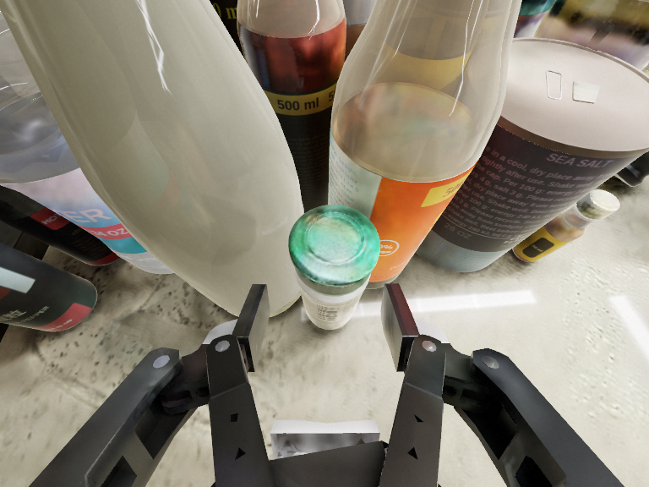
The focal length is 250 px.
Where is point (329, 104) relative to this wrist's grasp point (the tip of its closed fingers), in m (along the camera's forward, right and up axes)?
(0.014, 0.002, 0.114)

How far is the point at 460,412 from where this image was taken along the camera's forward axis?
0.096m

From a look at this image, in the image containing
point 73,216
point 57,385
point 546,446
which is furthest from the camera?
point 57,385

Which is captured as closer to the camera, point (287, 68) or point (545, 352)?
point (287, 68)

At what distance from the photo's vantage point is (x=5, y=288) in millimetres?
148

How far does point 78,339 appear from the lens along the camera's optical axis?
196 millimetres

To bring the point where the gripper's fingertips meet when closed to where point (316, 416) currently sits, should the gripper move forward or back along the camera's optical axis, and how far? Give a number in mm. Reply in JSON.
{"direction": "forward", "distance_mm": 30}

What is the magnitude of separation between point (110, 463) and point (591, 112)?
225 mm

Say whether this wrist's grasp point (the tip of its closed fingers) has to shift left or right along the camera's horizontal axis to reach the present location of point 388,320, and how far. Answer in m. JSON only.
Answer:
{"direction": "right", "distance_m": 0.030}

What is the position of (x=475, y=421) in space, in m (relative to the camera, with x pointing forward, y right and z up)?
(0.091, 0.054, -0.064)

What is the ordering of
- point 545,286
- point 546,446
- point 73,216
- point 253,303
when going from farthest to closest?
point 545,286
point 73,216
point 253,303
point 546,446

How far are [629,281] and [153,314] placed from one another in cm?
41.0

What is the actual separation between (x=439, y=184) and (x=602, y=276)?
0.789 ft

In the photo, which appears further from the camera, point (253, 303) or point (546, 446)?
point (253, 303)

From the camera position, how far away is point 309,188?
21.4cm

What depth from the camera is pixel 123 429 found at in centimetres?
6.9

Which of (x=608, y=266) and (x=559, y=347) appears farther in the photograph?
(x=608, y=266)

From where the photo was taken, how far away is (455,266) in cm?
21.6

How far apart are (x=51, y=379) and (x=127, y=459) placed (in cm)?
18.6

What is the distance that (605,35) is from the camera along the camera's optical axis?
13.9 cm

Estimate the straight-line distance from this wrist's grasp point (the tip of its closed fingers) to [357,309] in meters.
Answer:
0.075

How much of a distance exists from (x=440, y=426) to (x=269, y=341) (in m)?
0.153

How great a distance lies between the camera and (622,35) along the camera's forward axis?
0.137 meters

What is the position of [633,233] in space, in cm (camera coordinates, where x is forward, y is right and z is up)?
(24.5, 30.1, 0.9)

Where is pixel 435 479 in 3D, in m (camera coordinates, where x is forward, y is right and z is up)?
(0.056, 0.025, -0.052)

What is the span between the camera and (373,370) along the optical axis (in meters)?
0.186

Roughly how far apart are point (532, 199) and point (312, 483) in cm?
16.1
